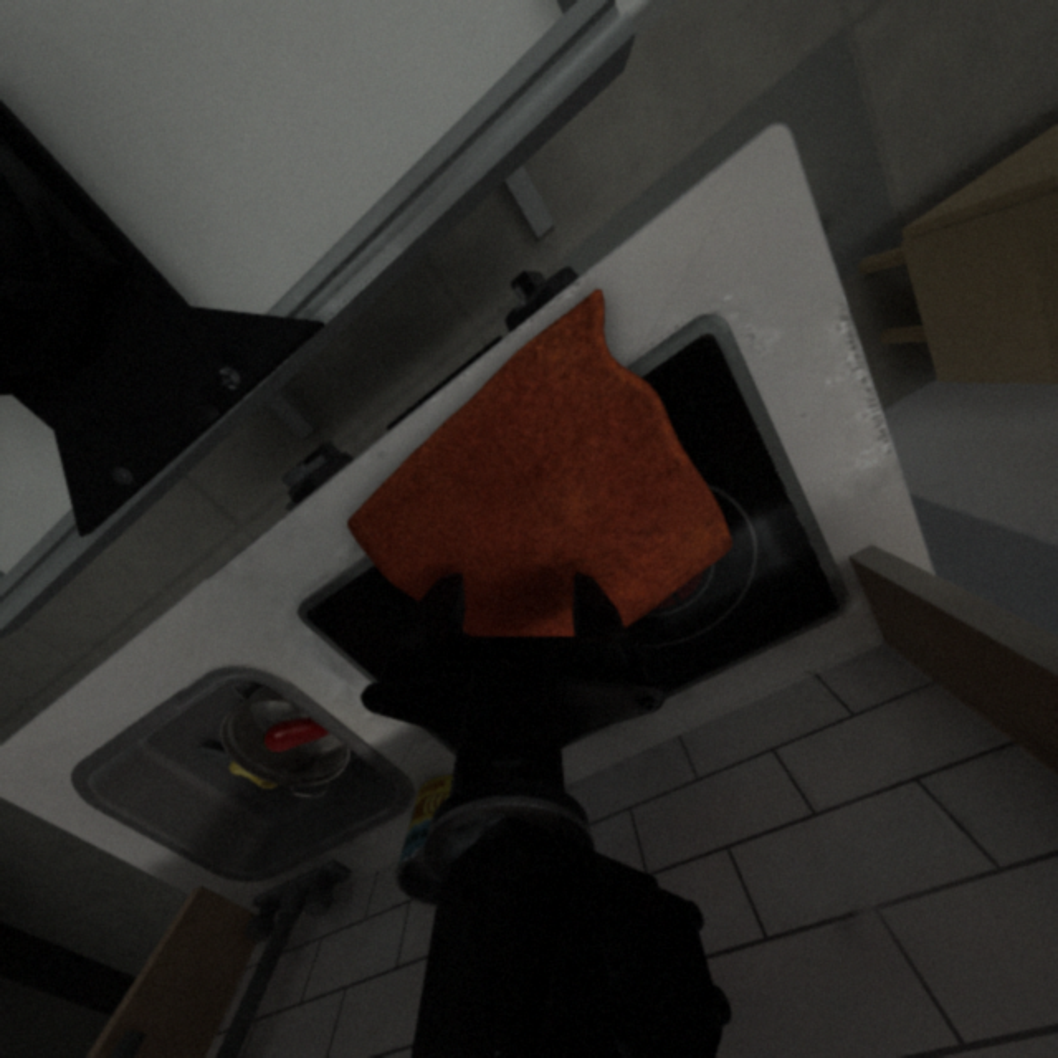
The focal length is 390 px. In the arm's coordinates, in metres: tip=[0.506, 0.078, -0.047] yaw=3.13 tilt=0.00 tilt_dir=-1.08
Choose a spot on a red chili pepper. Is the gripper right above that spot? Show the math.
Red chili pepper: at (276, 733)
Spot straight below the gripper: (519, 573)
Error right in the image ≈ -0.194 m
Error up in the image ≈ -0.164 m
Image right, in the arm's axes = (cos(yaw), sin(yaw)) = (cos(3.13), sin(3.13)) = (-1.000, 0.012)
Image up, in the arm's axes = (-sin(yaw), cos(yaw)) = (-0.012, -1.000)
Move = error right × image right + error up × image up = -0.194 × (-1.000, 0.012) + (-0.164) × (-0.012, -1.000) = (0.196, 0.162) m
New position = tip + move = (0.506, 0.078) + (0.196, 0.162) = (0.702, 0.240) m
Distance to move = √(0.196² + 0.162²) = 0.254 m
Lined up (within 0.02 m)? 0.254 ≥ 0.02, so no
